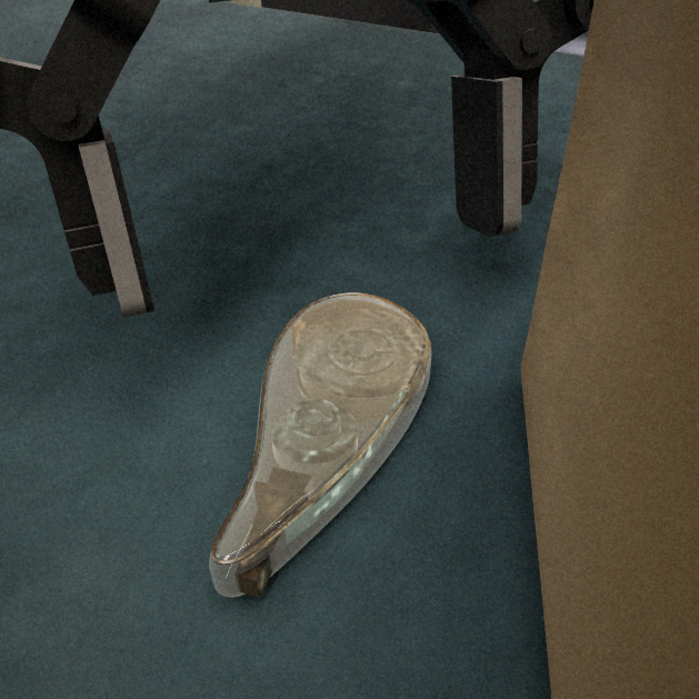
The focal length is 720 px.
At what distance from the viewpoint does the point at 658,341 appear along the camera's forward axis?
7.8 cm

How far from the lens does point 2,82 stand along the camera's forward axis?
0.435ft

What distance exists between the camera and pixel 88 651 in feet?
0.448

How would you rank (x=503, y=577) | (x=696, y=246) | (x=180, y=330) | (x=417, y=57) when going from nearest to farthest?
(x=696, y=246) < (x=503, y=577) < (x=180, y=330) < (x=417, y=57)

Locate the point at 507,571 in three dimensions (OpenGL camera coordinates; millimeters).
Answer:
(33, -46, -149)

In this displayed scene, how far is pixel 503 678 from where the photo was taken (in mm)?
132

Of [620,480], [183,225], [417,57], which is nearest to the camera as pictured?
[620,480]

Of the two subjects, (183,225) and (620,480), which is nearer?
(620,480)

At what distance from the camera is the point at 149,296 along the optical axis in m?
0.153

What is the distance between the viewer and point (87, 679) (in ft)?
0.435

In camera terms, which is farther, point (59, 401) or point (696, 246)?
point (59, 401)

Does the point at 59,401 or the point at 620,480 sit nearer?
the point at 620,480

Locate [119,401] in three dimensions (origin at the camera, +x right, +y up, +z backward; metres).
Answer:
(-0.060, -0.014, -0.186)

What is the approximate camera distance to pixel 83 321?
211 millimetres

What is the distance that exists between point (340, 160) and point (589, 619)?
8.64 inches

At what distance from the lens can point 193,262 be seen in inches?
9.20

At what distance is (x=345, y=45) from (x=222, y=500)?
11.88 inches

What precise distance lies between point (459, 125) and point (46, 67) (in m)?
0.098

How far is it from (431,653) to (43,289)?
0.160 m

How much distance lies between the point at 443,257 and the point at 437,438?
0.079 m

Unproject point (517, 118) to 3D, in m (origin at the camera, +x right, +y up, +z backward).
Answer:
(0.039, 0.054, -0.167)

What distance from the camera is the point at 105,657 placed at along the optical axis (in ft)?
0.445

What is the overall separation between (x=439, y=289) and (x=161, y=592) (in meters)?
0.121
